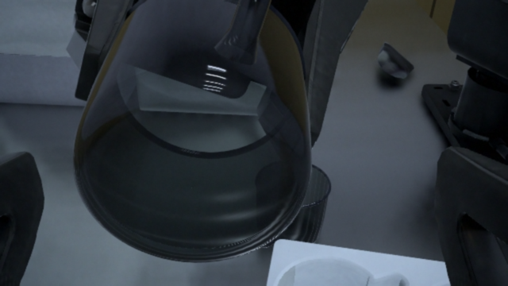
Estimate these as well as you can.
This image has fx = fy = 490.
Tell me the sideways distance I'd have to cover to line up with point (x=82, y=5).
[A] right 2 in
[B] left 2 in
[B] left 2 in
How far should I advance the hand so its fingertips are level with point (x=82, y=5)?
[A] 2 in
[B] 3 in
[B] 3 in
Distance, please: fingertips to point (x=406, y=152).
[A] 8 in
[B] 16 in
[B] 16 in
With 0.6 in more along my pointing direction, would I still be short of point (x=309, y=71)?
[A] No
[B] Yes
[B] Yes
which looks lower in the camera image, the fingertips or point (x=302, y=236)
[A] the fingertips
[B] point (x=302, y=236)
[B] point (x=302, y=236)
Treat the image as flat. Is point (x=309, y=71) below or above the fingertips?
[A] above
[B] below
[A] above
